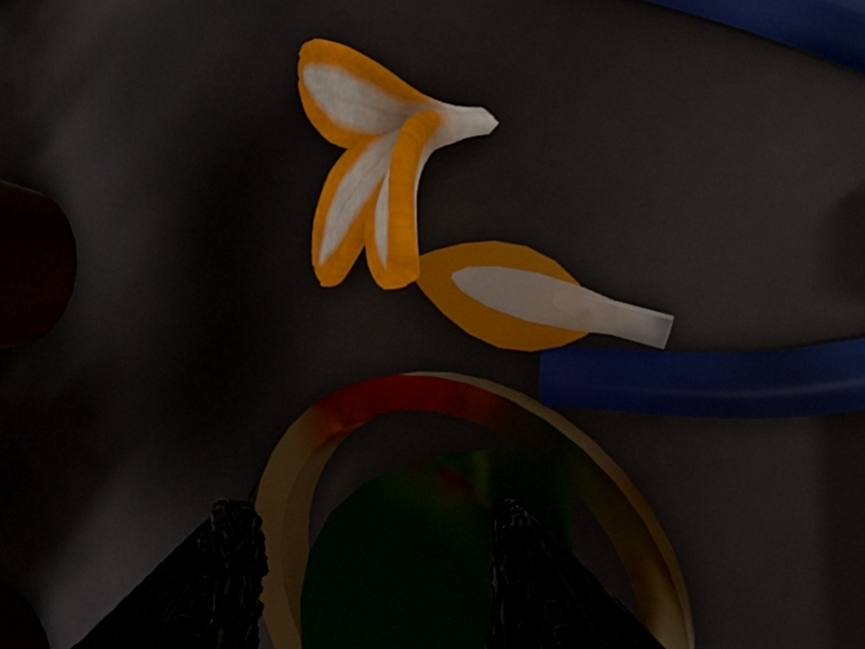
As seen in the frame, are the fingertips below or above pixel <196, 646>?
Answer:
above
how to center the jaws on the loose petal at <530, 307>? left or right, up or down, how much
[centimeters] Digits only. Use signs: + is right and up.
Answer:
3.0, 0.2
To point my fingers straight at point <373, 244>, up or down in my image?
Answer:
up
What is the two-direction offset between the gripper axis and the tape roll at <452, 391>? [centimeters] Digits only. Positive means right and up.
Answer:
1.5, -1.3
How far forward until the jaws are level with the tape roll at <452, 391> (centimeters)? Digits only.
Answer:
5.5
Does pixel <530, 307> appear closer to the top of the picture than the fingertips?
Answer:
yes
